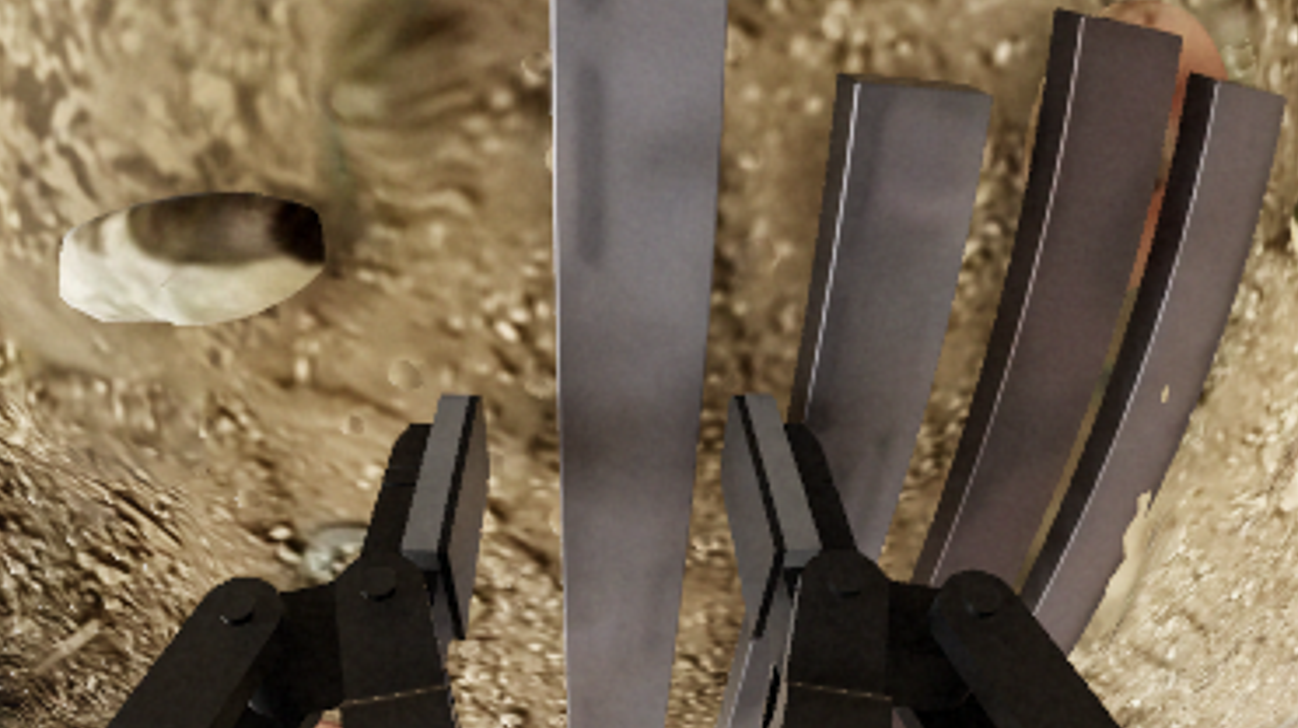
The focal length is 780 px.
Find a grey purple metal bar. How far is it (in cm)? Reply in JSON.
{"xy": [662, 33], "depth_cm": 10.4}
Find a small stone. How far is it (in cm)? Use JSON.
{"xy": [222, 267], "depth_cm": 11.9}
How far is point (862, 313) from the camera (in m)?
0.12
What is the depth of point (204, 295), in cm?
12.1
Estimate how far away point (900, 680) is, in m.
0.09
